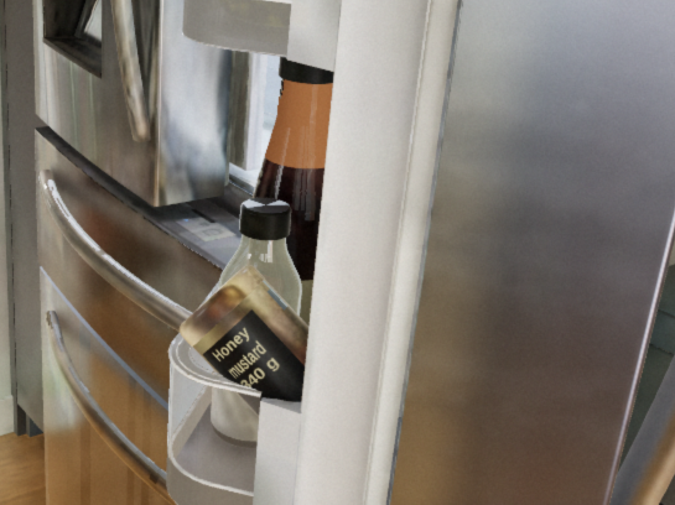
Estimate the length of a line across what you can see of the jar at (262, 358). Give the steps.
Physical span ≈ 5.0 cm
Opposite edges: (236, 383), (303, 321)
Span in pixels = √((303 - 236)² + (383 - 321)²) = 91 px
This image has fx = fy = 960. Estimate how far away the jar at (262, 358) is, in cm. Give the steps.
Distance = focal length · physical span / span in pixels = 960 · 5.0 / 91 = 52.7 cm
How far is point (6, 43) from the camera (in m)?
1.850
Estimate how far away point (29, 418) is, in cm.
216.8
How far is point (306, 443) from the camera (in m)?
0.507
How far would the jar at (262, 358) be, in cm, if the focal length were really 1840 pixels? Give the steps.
Distance = focal length · physical span / span in pixels = 1840 · 5.0 / 91 = 101.1 cm
